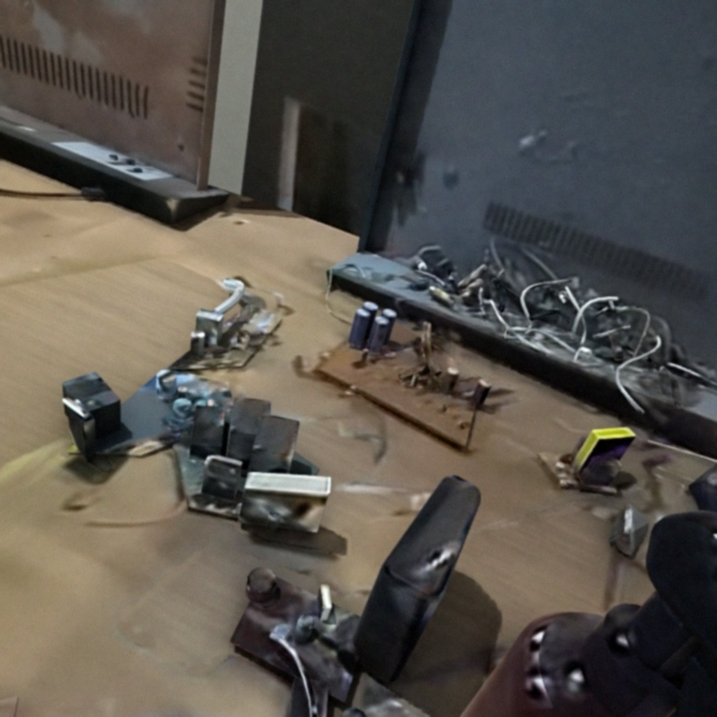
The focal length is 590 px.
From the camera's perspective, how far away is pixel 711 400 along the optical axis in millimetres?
538

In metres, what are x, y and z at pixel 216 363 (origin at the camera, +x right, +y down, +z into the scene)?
(-0.113, 0.004, 0.467)

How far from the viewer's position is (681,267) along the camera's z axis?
1.822ft

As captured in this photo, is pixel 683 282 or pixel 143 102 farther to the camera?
pixel 143 102

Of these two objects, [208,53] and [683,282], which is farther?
[208,53]

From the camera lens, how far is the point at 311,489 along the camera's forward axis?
334mm

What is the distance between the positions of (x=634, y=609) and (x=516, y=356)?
0.388 metres

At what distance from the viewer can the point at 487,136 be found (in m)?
0.585

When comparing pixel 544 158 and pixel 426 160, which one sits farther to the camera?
pixel 426 160

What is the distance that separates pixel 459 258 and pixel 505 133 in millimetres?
133

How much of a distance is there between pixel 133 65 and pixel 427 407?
1.714 ft

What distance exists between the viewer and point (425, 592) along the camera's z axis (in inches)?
9.99

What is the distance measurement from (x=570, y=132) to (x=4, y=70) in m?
0.696

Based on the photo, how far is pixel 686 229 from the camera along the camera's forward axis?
0.543 meters

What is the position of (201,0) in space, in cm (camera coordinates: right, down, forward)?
(-16.7, -37.9, 62.1)

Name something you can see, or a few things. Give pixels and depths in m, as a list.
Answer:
- transformer board [600,456]: 0.443 m
- brown board [444,398]: 0.494 m
- dark red circuit board [327,656]: 0.293 m
- small grey block [627,539]: 0.394 m
- black power adapter [446,521]: 0.288 m

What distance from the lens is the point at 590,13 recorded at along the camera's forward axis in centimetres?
51.6

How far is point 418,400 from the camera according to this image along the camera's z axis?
48.4 centimetres
